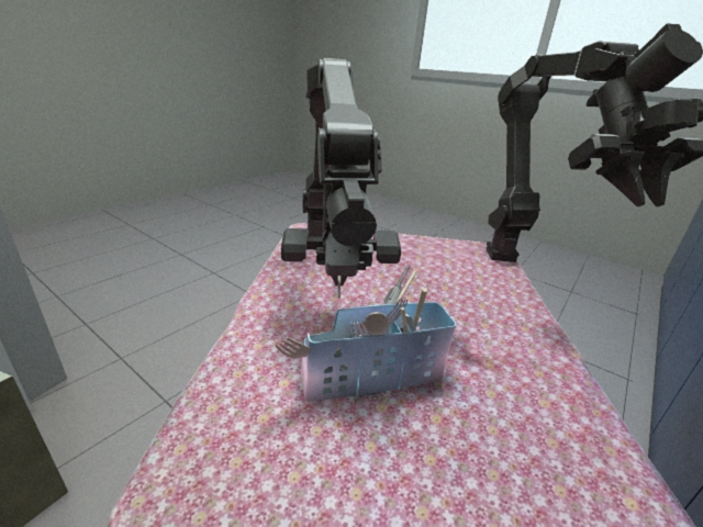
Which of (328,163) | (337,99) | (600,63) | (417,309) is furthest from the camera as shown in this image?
(600,63)

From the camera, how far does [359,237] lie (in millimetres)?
476

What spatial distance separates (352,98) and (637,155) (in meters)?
0.41

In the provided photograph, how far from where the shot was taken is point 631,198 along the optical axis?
557mm

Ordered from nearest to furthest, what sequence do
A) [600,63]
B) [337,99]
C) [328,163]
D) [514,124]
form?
[328,163] → [337,99] → [600,63] → [514,124]

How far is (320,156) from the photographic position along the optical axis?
1.579 ft

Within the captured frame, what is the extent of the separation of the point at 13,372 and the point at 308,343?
1106mm

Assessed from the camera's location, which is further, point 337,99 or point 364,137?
point 337,99

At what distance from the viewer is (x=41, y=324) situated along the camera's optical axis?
1.14m

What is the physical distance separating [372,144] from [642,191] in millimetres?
395

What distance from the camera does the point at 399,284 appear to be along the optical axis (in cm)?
77.4

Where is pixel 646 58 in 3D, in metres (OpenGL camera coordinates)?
(0.406, 0.282, -0.525)

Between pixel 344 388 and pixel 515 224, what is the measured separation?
572 millimetres

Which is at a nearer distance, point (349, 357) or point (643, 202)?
point (349, 357)

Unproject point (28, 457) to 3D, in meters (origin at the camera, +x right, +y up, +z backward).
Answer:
(-0.718, -0.431, -0.827)

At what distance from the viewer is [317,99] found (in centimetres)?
67.6

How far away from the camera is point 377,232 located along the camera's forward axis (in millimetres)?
612

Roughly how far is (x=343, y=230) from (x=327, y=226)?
0.278 feet

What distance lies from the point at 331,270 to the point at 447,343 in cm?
18.8

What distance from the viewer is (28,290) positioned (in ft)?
3.55

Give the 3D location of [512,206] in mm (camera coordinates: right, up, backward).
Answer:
(356, 124, -838)

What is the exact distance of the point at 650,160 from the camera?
0.58m

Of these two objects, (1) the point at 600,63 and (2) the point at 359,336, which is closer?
(2) the point at 359,336
